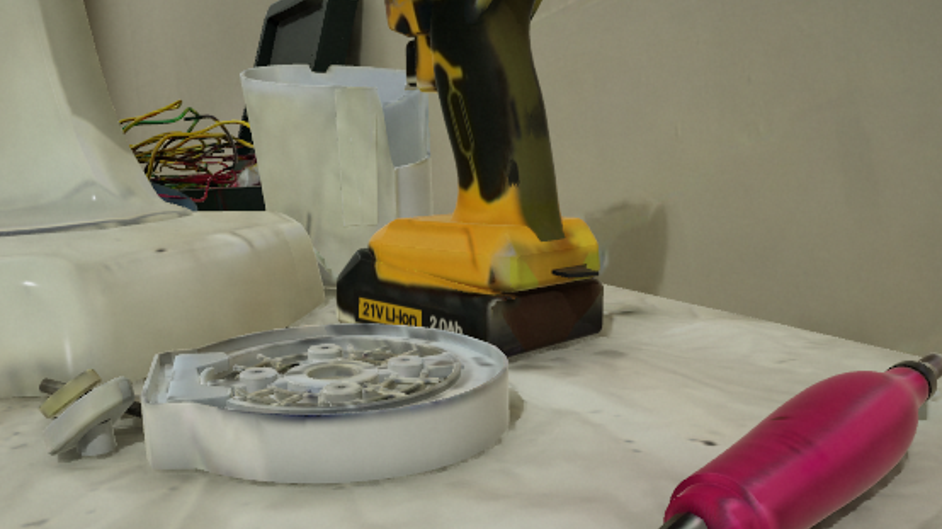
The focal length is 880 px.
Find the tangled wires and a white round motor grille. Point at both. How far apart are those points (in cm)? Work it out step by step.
Tangled wires: pixel (194, 179), depth ≈ 94.6 cm
White round motor grille: pixel (327, 427), depth ≈ 24.0 cm
Difference in the image plane ≈ 28.1 cm
Depth difference = 94.6 - 24.0 = 70.6 cm
Total distance = sqrt(difference in the image plane^2 + depth difference^2) = sqrt(28.1^2 + 70.6^2) = 76.0 cm
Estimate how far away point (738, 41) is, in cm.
47.6
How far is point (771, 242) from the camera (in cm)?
47.2
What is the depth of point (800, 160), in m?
0.448
